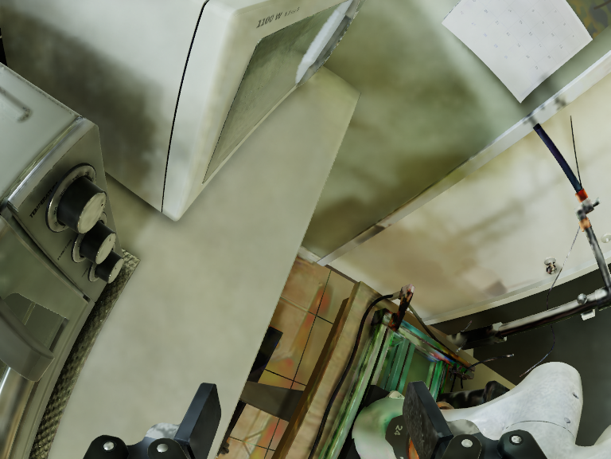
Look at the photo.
In camera coordinates, pixel (535, 373) has a depth of 285 mm.
Relative to pixel (191, 300), pixel (475, 270) is further back by 891 mm.
In this photo, of pixel (360, 107) and pixel (398, 215), the more distant one is pixel (398, 215).
Behind pixel (375, 378), at a greater camera distance, sits pixel (352, 181), by 522 mm.
Straight-line distance, pixel (475, 270) to pixel (352, 181): 768 mm.
Going straight from pixel (360, 107) to pixel (191, 300) covers 726 mm.
